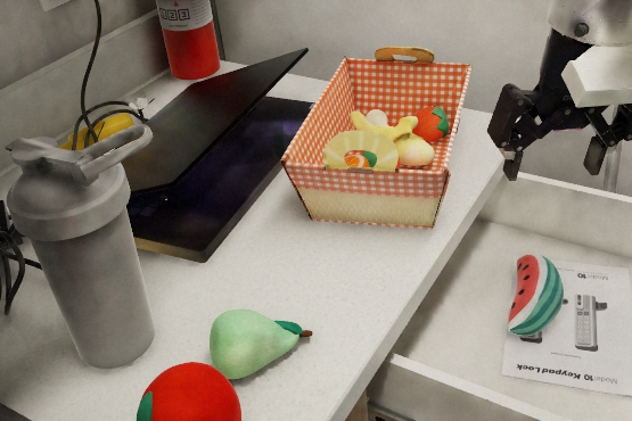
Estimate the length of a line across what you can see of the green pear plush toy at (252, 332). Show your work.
Physical span ≈ 5.6 cm
Edge pixels: (238, 309), (270, 361)
Span in the image = √((270 - 238)² + (361 - 309)²) = 61 px
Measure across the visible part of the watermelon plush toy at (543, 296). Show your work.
Physical span ≈ 5.8 cm
Edge pixels: (515, 292), (563, 299)
Span in the image = √((563 - 515)² + (299 - 292)²) = 49 px
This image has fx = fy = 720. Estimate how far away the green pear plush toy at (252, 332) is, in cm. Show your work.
Depth = focal length × physical span / span in the image = 720 × 5.6 / 61 = 66.1 cm
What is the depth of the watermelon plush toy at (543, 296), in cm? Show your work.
Depth = focal length × physical span / span in the image = 720 × 5.8 / 49 = 85.2 cm
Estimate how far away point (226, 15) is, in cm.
130.6
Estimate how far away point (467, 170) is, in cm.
92.5
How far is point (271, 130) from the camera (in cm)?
101.3
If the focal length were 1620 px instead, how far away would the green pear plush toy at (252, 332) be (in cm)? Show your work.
Depth = focal length × physical span / span in the image = 1620 × 5.6 / 61 = 148.7 cm
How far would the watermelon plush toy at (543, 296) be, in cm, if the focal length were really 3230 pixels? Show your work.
Depth = focal length × physical span / span in the image = 3230 × 5.8 / 49 = 382.3 cm
